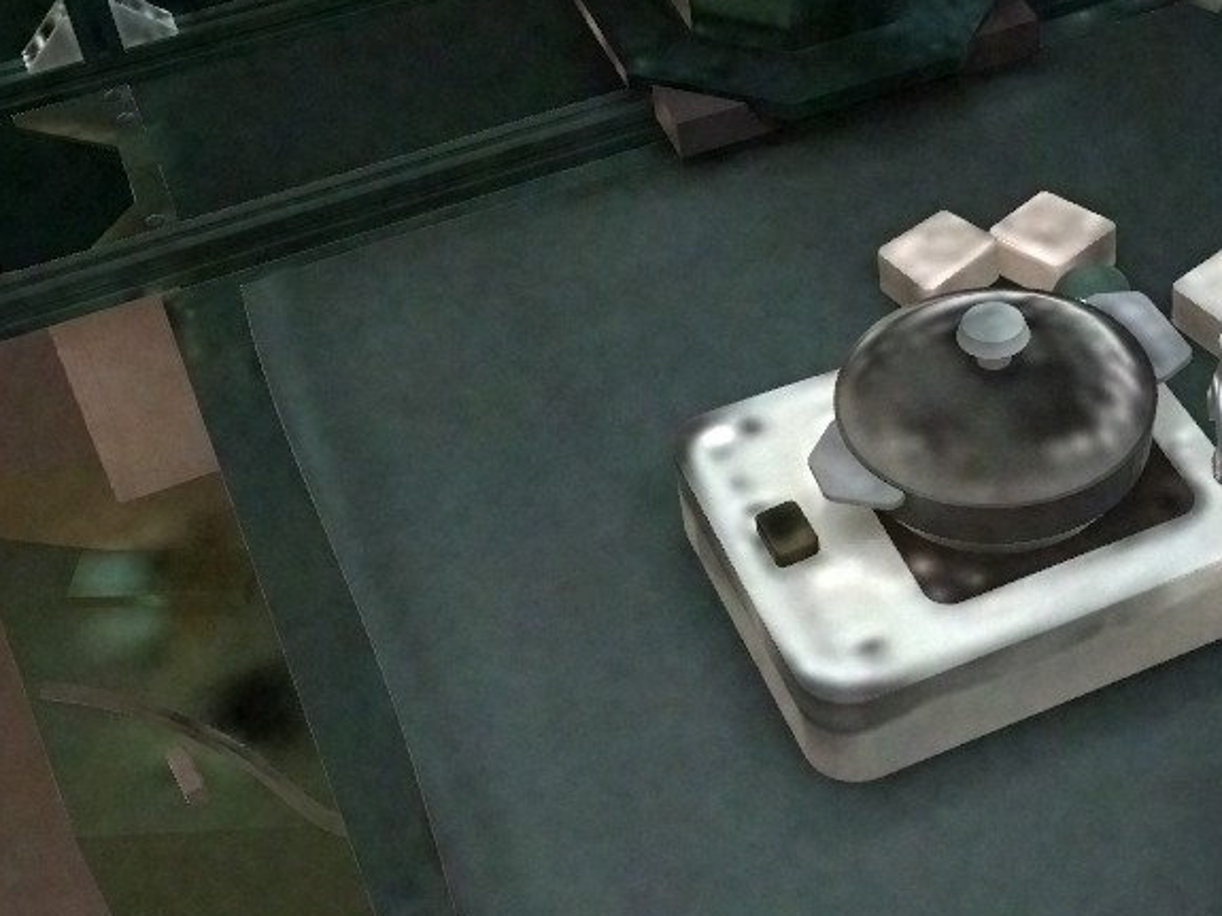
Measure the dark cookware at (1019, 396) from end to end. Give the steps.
True span ≈ 11.3 cm
Opposite edges: (839, 396), (1151, 396)
Span in the image = 1151 − 839 = 312 px
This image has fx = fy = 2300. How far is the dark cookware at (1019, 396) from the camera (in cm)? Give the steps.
Distance from the camera = focal length × true span / span in the image = 2300 × 11.3 / 312 = 83.3 cm
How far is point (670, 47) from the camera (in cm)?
108.6
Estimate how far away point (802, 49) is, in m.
1.080
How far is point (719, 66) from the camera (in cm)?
107.3
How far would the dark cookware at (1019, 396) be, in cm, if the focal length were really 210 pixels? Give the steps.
Distance from the camera = focal length × true span / span in the image = 210 × 11.3 / 312 = 7.6 cm
